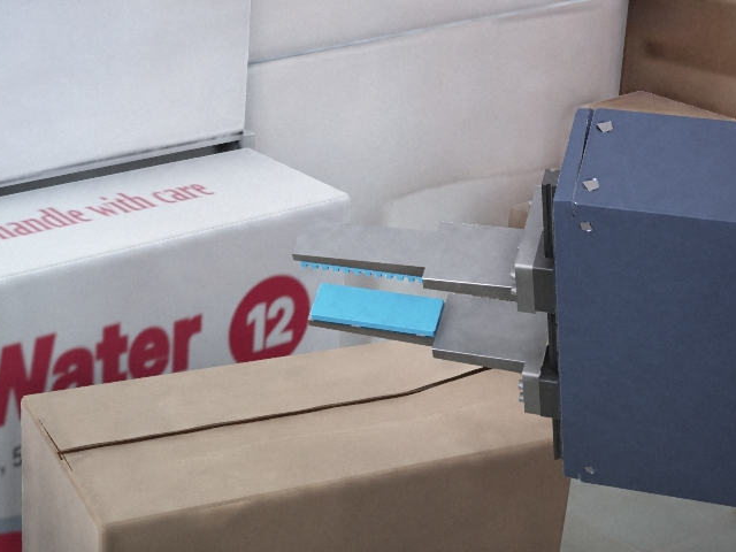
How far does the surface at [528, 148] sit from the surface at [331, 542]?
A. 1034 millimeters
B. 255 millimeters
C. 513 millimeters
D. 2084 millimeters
C
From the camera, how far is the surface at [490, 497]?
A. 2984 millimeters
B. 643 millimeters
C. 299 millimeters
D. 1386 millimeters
B
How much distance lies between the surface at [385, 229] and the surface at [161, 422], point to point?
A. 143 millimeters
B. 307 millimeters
A
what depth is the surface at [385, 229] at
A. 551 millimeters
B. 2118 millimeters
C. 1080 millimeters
A
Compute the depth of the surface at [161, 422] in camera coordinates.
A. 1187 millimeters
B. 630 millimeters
B
